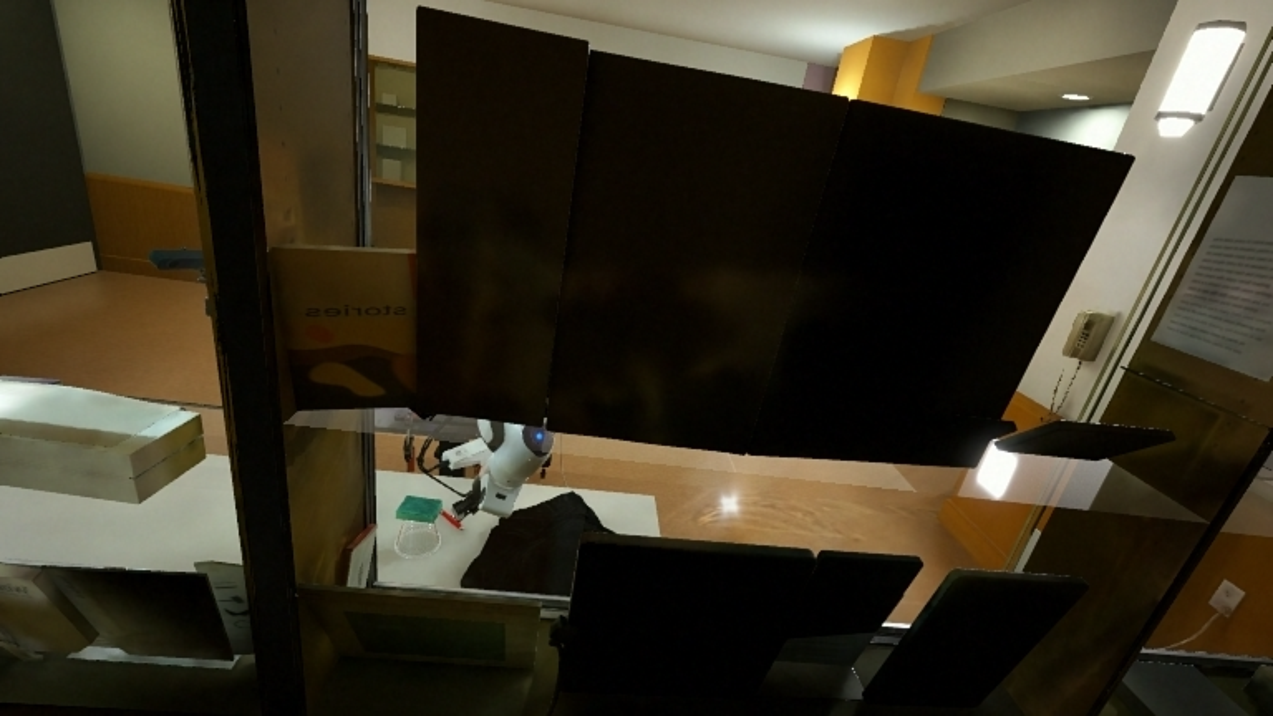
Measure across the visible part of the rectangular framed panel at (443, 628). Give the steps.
True size ≈ 29.1 cm
Endpoints: (316, 619), (536, 636)
Size in the image = √((536 - 316)² + (636 - 619)²) = 221 px
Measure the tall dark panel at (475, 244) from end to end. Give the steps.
True size ≈ 39.4 cm
Endpoints: (455, 415), (503, 23)
Size in the image = √((503 - 455)² + (415 - 23)²) = 395 px
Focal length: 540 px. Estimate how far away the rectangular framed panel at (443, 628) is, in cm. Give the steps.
Depth = focal length × true size / size in the image = 540 × 29.1 / 221 = 71.1 cm
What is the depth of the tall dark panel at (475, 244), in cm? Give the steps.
Depth = focal length × true size / size in the image = 540 × 39.4 / 395 = 53.9 cm
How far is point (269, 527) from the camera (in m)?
0.617
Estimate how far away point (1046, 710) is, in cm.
87.5
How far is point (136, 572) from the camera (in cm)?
62.6
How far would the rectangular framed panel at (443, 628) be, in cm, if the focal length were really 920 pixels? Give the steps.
Depth = focal length × true size / size in the image = 920 × 29.1 / 221 = 121.1 cm
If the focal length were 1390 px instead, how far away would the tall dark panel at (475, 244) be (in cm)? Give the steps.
Depth = focal length × true size / size in the image = 1390 × 39.4 / 395 = 138.6 cm
